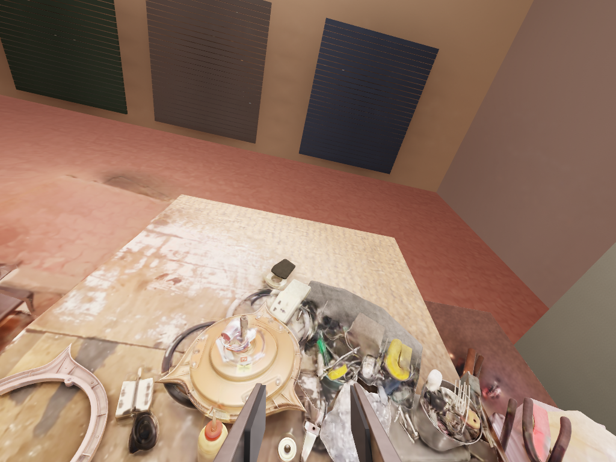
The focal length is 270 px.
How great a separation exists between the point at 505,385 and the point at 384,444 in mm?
1297

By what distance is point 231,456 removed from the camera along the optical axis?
11.5 cm

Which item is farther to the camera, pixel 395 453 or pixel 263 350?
pixel 263 350

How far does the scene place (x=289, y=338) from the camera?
60.4 centimetres

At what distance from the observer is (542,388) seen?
3.542 ft

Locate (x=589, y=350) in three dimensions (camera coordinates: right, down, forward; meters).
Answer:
(1.405, 0.596, 1.339)

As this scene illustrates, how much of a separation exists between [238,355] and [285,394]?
117 millimetres

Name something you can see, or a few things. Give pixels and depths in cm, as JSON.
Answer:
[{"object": "metal pot", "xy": [444, 432], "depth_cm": 44.8}, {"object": "gold stepped round housing", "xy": [246, 346], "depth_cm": 50.8}]

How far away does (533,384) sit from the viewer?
3.569 ft

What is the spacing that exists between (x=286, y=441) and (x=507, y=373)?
3.556 feet

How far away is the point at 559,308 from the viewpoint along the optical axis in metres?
1.512

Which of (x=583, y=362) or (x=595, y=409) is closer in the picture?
(x=595, y=409)

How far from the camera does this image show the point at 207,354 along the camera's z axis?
54.6cm

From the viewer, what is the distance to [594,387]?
4.236 feet

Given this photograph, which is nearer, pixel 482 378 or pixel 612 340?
pixel 482 378

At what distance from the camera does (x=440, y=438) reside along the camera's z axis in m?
0.462

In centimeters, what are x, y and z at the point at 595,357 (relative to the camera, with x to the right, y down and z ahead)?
(140.3, 61.7, 130.7)

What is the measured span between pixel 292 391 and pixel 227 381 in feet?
0.409
